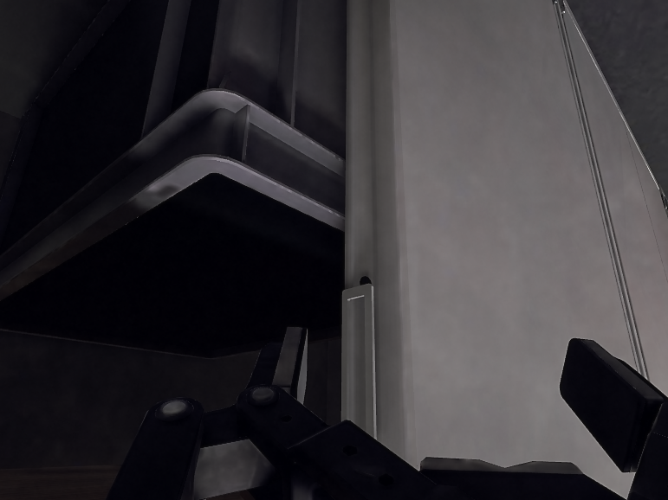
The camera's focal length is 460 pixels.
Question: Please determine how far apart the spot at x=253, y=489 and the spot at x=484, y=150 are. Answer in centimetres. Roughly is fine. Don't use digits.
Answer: Thirty-nine centimetres

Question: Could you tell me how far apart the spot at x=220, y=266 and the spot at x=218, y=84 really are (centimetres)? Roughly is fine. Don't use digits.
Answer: Twenty centimetres

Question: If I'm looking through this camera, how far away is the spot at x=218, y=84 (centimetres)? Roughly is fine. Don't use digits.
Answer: Twenty-seven centimetres

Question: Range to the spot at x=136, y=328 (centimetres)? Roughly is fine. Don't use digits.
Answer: Sixty-eight centimetres

